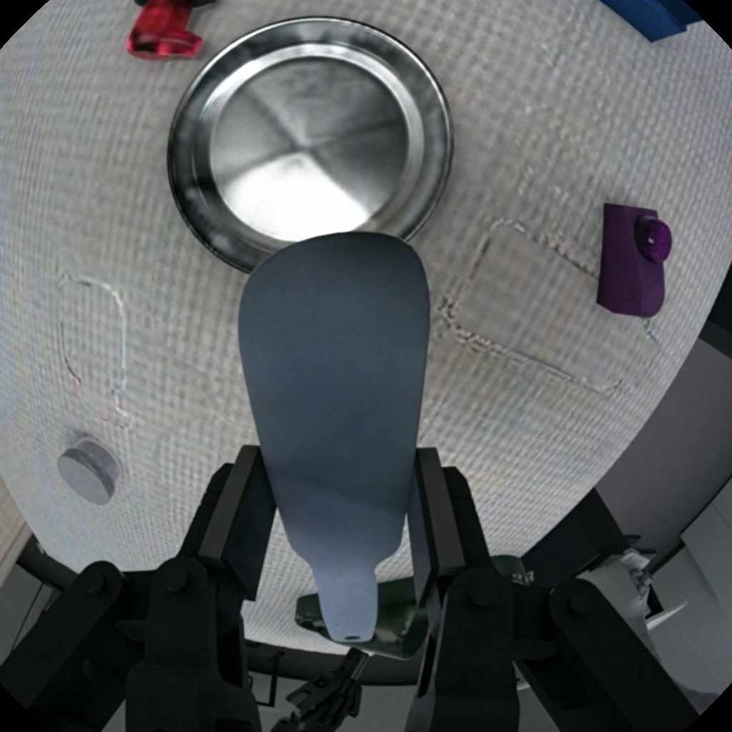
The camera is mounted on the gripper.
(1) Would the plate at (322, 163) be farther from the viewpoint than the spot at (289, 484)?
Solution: yes
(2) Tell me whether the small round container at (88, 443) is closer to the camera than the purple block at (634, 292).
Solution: no
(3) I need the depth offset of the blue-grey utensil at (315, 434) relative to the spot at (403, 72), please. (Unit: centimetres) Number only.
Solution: -4.3
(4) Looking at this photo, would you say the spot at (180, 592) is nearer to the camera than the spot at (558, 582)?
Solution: yes
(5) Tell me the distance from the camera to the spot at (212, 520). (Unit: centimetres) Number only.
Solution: 6.1
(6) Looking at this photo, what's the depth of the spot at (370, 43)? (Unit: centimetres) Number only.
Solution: 10.7
